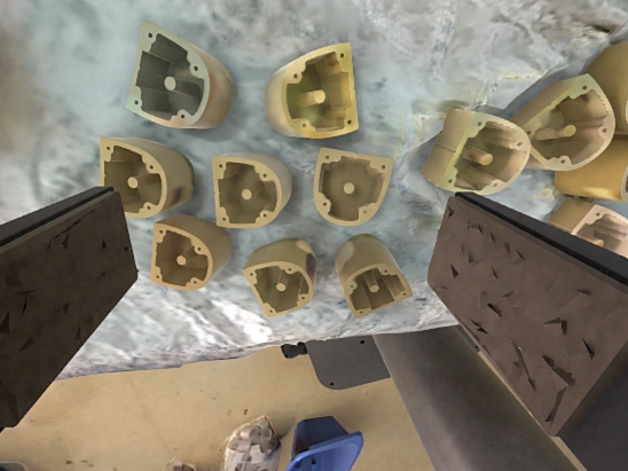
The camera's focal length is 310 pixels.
whats closer to the camera the spot at [340, 464] or the spot at [207, 351] -> The spot at [340, 464] and the spot at [207, 351] differ in depth, and the closer of them is the spot at [207, 351].
Which sits in front relative to the camera, the spot at [340, 130] or the spot at [534, 210]? -> Of the spot at [340, 130] and the spot at [534, 210], the one in front from the camera's view is the spot at [340, 130].
Let me know the depth of the spot at [446, 461]. Give it in mm. -> The distance from the camera to the spot at [446, 461] is 413 millimeters.
Range to the spot at [249, 73]? Give it in mm. -> The camera depth at the spot at [249, 73] is 208 millimeters.
What depth does the camera see the spot at [463, 274] at? Give it in mm. -> The spot at [463, 274] appears at a camera distance of 72 millimeters.
